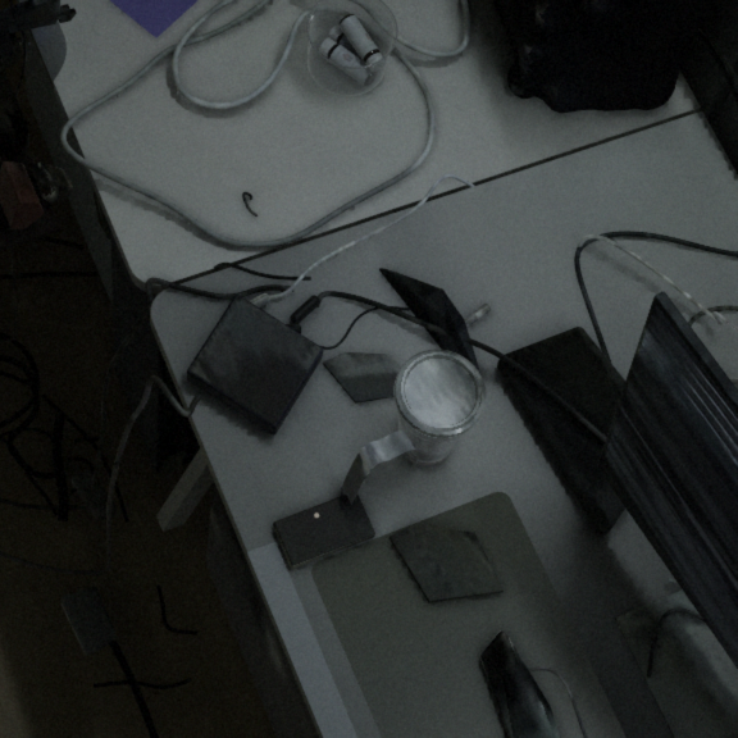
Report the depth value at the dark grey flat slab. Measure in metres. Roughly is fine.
about 2.2 metres
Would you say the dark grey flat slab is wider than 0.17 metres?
nope
